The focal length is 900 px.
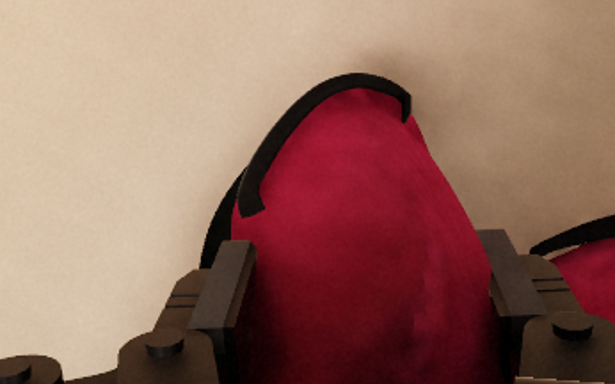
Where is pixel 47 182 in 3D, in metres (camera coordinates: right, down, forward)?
(-0.058, -0.002, 0.201)

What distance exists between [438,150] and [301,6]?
44 mm

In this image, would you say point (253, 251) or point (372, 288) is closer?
point (372, 288)

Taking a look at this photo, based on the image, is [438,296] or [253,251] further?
[253,251]

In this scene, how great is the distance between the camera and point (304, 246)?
0.134 m

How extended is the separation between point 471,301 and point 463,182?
7.9 centimetres

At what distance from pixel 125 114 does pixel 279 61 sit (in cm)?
3.6

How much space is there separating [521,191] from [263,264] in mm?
75

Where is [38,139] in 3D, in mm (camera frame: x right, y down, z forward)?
(-60, -12, 202)

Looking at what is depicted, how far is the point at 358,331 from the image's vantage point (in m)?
0.105

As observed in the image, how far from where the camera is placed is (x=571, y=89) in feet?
0.643

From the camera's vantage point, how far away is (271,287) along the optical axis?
139 mm

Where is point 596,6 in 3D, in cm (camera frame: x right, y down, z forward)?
(6.4, -4.1, 19.7)

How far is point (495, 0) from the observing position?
0.650ft

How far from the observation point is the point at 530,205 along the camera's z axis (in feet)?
0.640

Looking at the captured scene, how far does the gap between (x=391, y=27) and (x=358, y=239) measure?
9.2cm

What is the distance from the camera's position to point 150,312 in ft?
0.650

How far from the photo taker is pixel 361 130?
0.144 metres

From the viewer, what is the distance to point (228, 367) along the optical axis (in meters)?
0.124

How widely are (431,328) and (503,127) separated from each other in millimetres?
106
